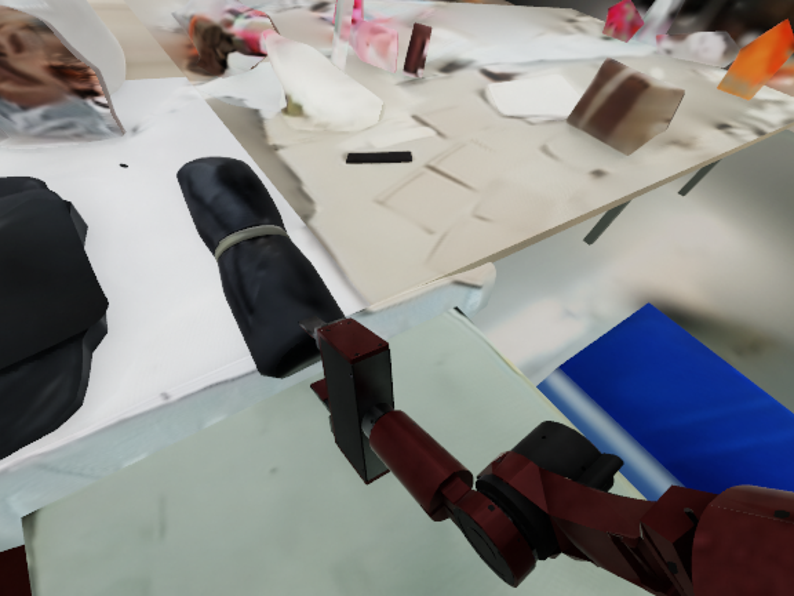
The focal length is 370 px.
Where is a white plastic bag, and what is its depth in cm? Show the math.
Position in the image: (306, 75)
Edge pixels: (286, 122), (332, 62)
Apparent size = √((332 − 286)² + (122 − 62)²) = 76 px
Physical size ≈ 21.4 cm
Distance from the camera = focal length × physical size ÷ apparent size = 370 × 21.4 ÷ 76 = 104.2 cm
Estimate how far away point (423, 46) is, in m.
1.293
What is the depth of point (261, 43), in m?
1.078
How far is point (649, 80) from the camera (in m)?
1.119
